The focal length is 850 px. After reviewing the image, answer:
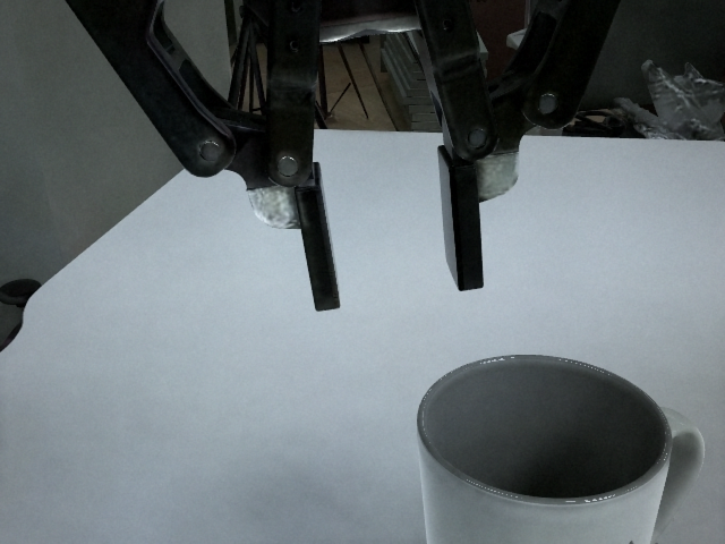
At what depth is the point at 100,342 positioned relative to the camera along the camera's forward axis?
60.4cm

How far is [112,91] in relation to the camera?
5.950 feet

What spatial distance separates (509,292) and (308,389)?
0.192 meters

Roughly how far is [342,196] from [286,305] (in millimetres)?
230

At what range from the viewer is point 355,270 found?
69.5 cm

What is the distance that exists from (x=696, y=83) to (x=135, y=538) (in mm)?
1679

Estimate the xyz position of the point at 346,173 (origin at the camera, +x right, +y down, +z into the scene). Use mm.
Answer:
(-18, -105, 908)

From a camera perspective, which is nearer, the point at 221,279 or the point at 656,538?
the point at 656,538

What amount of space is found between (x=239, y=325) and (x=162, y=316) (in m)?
0.063

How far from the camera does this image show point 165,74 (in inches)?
7.81

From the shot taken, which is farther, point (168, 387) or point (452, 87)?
point (168, 387)

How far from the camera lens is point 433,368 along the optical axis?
0.558 m

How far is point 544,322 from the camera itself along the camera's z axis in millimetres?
607

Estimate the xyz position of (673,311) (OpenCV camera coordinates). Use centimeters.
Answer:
(22.6, 2.8, 61.5)

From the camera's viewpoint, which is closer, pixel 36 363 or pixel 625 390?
pixel 625 390

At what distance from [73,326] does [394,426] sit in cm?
26.9

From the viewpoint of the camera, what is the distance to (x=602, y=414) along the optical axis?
0.318 meters

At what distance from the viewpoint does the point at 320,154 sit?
3.182 feet

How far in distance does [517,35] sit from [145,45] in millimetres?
1769

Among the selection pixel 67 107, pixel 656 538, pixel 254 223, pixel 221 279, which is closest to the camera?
pixel 656 538

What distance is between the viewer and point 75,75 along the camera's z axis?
5.465 ft

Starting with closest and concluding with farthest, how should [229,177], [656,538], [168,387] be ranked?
[656,538] → [168,387] → [229,177]

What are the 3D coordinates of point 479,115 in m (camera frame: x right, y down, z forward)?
(0.029, -0.039, 0.208)
